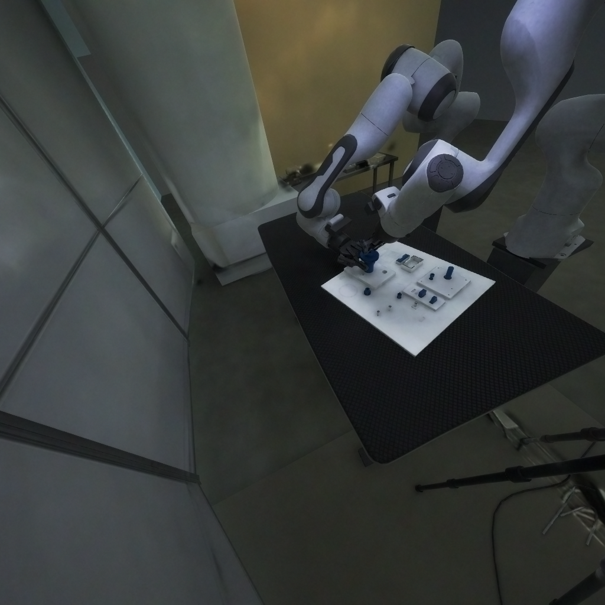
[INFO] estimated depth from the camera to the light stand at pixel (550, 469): 48cm
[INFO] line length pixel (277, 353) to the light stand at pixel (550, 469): 128cm
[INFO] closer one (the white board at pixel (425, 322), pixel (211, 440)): the white board at pixel (425, 322)
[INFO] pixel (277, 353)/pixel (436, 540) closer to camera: pixel (436, 540)
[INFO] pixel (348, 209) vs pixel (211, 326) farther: pixel (211, 326)
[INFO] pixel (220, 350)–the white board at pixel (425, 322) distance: 142cm
